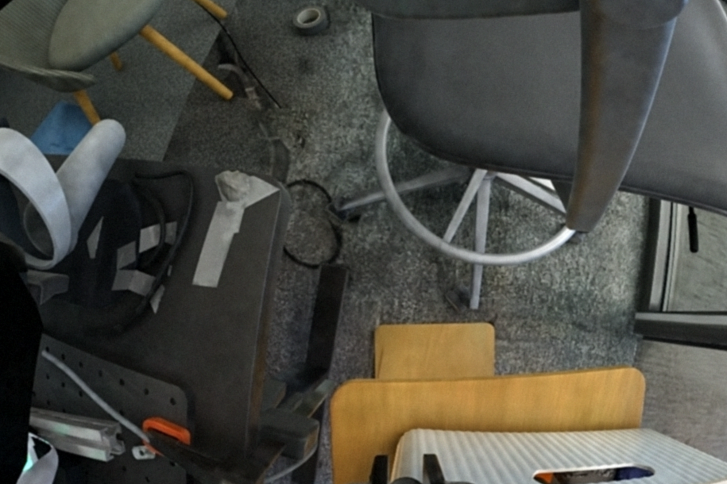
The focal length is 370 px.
Query: Tell me how much farther the gripper must advance to line up with the clamp at [280, 431].
Result: Around 11.8 cm
Query: What's the horizontal offset of the clamp at [280, 431] from the tool tip in this view?
Result: Left by 9.6 cm
